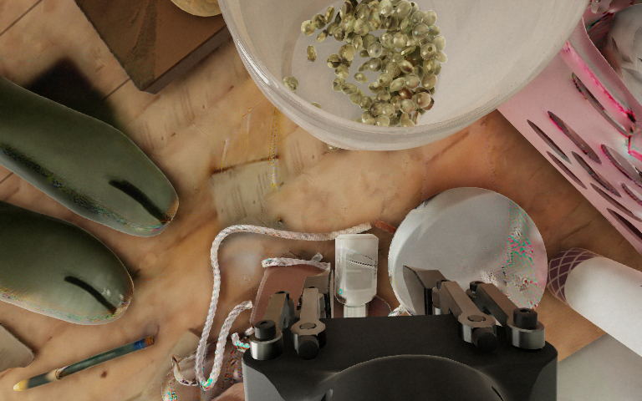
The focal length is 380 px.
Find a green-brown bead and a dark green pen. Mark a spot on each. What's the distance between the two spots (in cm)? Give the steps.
Green-brown bead: at (398, 70), depth ≈ 28.0 cm
Dark green pen: at (145, 341), depth ≈ 33.0 cm
Difference across the image ≈ 30.0 cm
Depth difference = 33.0 − 28.0 = 5.0 cm
Straight-line distance = √(difference across the image² + depth difference²) = √(30.0² + 5.0²) = 30.4 cm
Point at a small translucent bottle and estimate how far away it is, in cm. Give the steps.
Position in the image: (357, 253)
Edge pixels: (335, 275), (376, 276)
Apparent size = √((376 − 335)² + (276 − 275)²) = 41 px
Actual size ≈ 3.3 cm
Distance = focal length × actual size ÷ apparent size = 380 × 3.3 ÷ 41 = 30.6 cm
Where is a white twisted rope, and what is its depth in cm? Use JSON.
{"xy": [231, 316], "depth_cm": 29.6}
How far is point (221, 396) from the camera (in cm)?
32.1
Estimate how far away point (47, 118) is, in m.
0.278
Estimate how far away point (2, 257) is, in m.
0.294
